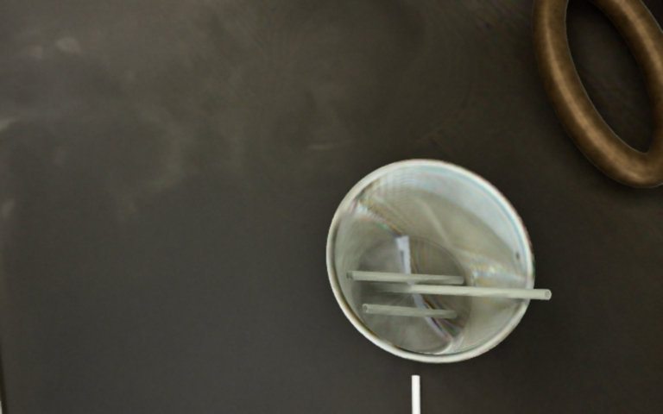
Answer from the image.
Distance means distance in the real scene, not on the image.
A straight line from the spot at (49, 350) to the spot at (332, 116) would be 11.8 centimetres long.
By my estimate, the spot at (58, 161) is 24.7 centimetres from the camera.
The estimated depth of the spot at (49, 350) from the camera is 22.7 centimetres.
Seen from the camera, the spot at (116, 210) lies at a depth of 24.1 centimetres.
